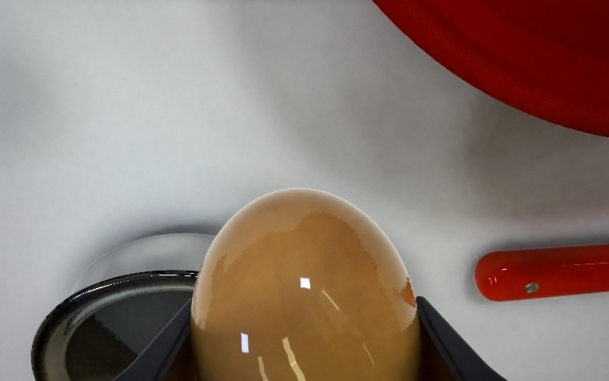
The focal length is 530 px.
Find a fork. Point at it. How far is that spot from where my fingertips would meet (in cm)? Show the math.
Where the fingertips would meet: pixel (311, 322), depth ≈ 11.3 cm
Fork: pixel (543, 265), depth ≈ 17.2 cm
Ahead = object depth − fingertip depth = 17.2 − 11.3 = 5.9 cm
Right of the fingertips ≈ 7.6 cm
Down from the fingertips ≈ -0.4 cm
Distance = √(ahead² + right² + down²) = √(5.9² + 7.6² + (-0.4)²) = 9.6 cm
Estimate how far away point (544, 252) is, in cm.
17.5
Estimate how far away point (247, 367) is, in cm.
8.2
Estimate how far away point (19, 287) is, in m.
0.188
